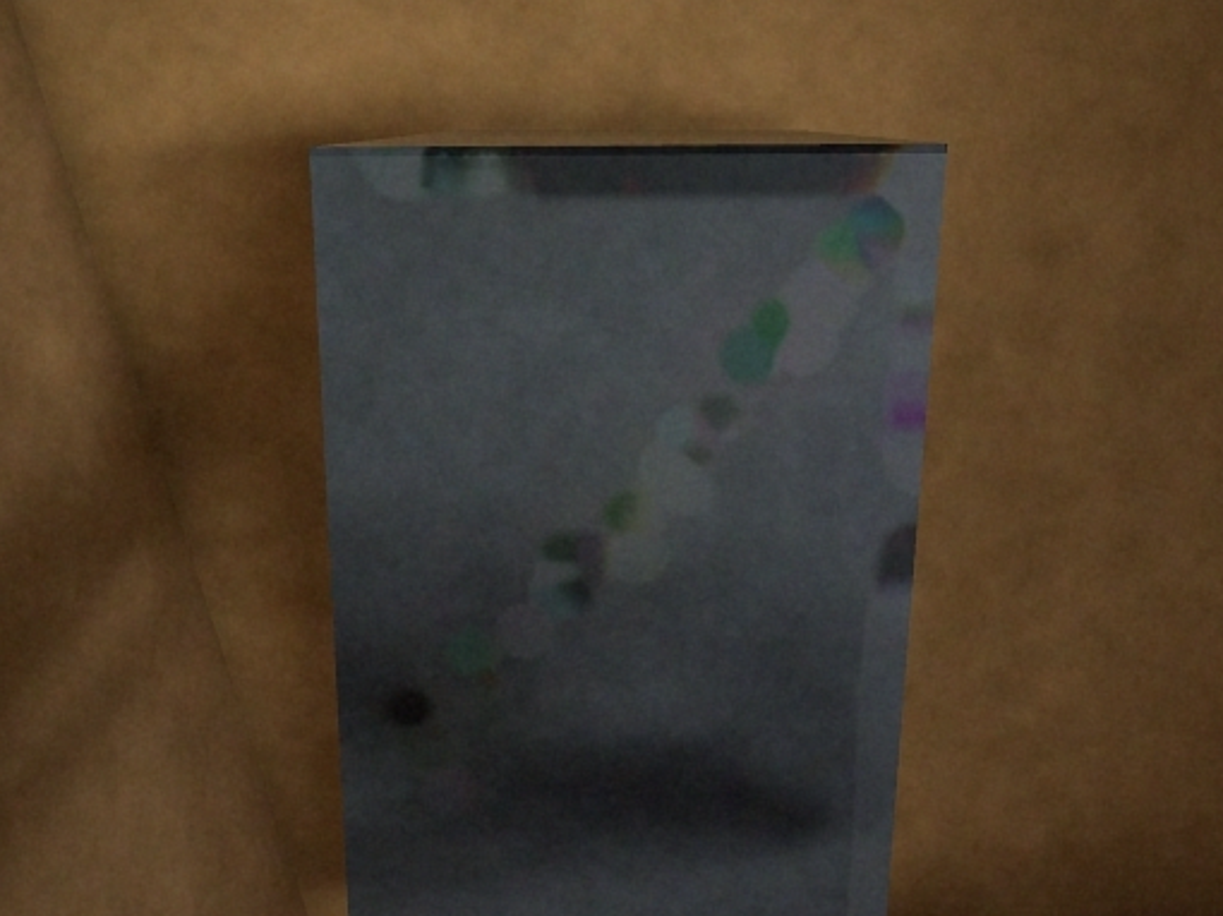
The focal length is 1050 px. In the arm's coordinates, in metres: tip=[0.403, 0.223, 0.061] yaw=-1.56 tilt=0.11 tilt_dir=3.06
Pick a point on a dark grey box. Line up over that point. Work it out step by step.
Dark grey box: pixel (737, 514)
Where the gripper would land: (598, 812)
Offset right in the picture ≈ 0.016 m
Offset up in the picture ≈ 0.043 m
Picture right, in the arm's axes = (cos(yaw), sin(yaw)) = (cos(-1.56), sin(-1.56)) = (0.011, -1.000)
Picture up, in the arm's axes = (-sin(yaw), cos(yaw)) = (1.000, 0.011)
Move = offset right × picture right + offset up × picture up = 0.016 × (0.011, -1.000) + 0.043 × (1.000, 0.011) = (0.043, -0.016) m
New position = tip + move = (0.403, 0.223) + (0.043, -0.016) = (0.446, 0.207) m
Length of the move = √(0.043² + (-0.016)²) = 0.046 m
Lined up before the move (within 0.02 m)? 0.046 ≥ 0.02, so no
